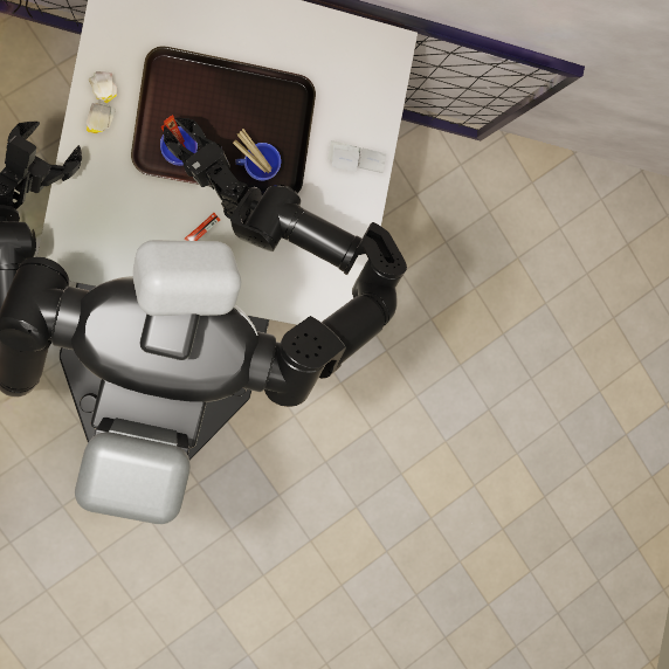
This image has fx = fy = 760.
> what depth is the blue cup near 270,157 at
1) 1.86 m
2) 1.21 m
1) 1.86 m
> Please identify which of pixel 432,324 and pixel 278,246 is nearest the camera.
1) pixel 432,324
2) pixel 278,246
2) pixel 278,246
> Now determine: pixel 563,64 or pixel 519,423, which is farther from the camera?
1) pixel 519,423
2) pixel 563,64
1) pixel 519,423
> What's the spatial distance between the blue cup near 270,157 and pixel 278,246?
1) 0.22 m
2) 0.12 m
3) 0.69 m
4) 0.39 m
1) 0.22 m
